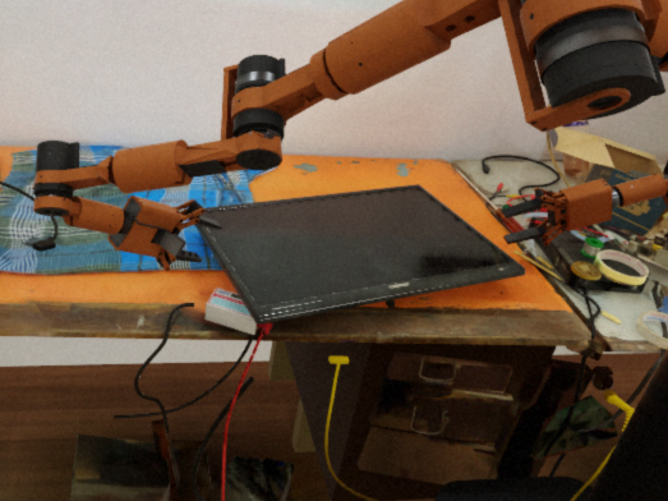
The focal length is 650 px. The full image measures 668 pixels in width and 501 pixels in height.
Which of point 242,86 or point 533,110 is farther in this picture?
point 242,86

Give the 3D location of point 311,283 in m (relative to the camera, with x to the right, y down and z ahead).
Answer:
(-0.044, 0.053, 1.128)

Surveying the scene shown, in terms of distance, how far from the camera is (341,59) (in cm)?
68.6

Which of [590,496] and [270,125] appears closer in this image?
[270,125]

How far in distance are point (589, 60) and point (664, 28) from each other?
0.080 m

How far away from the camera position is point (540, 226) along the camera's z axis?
1.402m

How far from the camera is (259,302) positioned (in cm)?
105.5

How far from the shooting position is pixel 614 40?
51.9 centimetres

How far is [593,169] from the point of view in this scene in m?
1.698

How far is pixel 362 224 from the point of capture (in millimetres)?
1328

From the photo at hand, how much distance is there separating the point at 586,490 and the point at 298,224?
0.752 metres

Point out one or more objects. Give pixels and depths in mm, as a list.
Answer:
- black flat screen [328,261]: 1194 mm

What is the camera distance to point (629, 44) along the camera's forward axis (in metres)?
0.523

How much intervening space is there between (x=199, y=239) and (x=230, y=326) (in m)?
0.249

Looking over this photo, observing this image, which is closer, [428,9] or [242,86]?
[428,9]

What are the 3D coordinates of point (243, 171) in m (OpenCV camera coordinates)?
(-0.222, -0.192, 1.552)

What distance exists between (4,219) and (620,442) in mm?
1108

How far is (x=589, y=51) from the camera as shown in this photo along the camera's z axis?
52.3 centimetres
